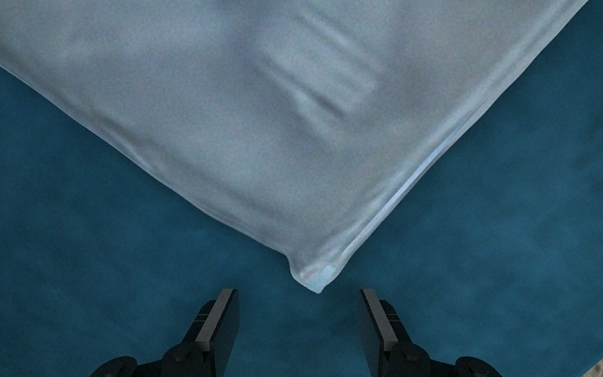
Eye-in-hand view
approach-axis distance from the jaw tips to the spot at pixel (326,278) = 0.8 centimeters.
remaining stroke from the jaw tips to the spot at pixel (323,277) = 0.8 centimeters.
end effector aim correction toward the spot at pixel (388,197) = Right by 4.2 centimeters and up by 5.4 centimeters.
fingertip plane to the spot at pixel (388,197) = 0.6 centimeters.
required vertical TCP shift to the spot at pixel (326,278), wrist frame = Up by 1.2 centimeters.
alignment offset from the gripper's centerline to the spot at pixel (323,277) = Right by 1.3 centimeters and up by 1.2 centimeters.
